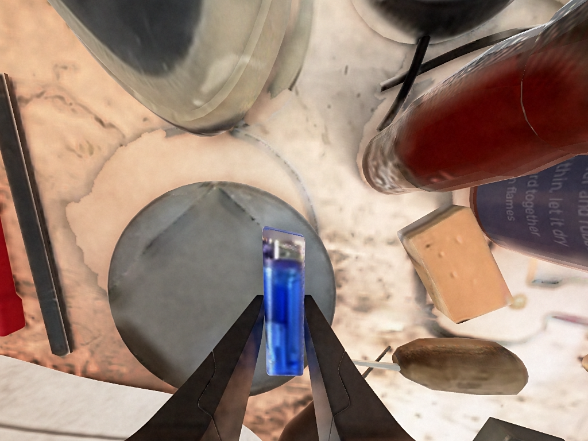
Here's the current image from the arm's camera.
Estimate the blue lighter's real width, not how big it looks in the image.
2.1 centimeters
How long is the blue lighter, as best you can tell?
8.0 centimeters
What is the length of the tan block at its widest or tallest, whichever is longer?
6.4 centimeters
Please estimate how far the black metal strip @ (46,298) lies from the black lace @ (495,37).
29.9 centimeters
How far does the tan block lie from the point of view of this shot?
9.7 centimeters
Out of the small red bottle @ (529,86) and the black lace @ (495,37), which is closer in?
the small red bottle
